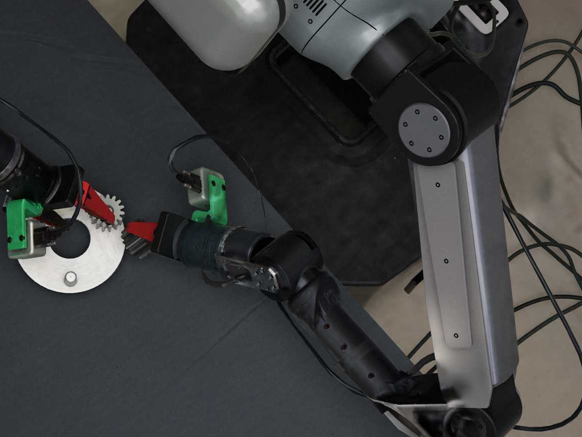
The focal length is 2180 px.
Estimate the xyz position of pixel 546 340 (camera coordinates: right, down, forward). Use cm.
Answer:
(42.9, 20.4, 365.5)

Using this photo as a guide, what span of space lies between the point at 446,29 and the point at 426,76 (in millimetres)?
1139

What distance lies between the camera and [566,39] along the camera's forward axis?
378.7cm

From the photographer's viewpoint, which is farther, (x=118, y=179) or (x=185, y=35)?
(x=118, y=179)

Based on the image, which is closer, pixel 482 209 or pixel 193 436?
pixel 482 209

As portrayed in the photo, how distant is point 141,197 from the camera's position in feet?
8.879

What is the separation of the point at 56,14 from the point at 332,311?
1.894 ft

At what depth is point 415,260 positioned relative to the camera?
3.335m

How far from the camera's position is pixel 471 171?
227.9 cm

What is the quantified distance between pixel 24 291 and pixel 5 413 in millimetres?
151

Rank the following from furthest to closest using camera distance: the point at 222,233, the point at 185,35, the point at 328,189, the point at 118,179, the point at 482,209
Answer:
the point at 328,189 > the point at 118,179 > the point at 222,233 > the point at 482,209 > the point at 185,35

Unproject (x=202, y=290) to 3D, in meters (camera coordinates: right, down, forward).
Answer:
(-0.109, 0.089, 2.688)

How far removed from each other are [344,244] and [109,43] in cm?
70.5

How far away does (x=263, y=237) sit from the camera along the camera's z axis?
2.492 meters

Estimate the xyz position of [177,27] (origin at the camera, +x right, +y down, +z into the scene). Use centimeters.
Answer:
(-11.1, -18.7, 214.1)

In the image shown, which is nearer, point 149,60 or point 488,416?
point 488,416

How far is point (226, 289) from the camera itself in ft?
8.832

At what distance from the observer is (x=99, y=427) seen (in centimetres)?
263.3

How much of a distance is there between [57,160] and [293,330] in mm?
362

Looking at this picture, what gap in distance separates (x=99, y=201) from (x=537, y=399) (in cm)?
129.5

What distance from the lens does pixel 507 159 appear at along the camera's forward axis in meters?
3.723

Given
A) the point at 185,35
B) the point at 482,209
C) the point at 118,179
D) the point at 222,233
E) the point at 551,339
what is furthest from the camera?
the point at 551,339

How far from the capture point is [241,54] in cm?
212.3
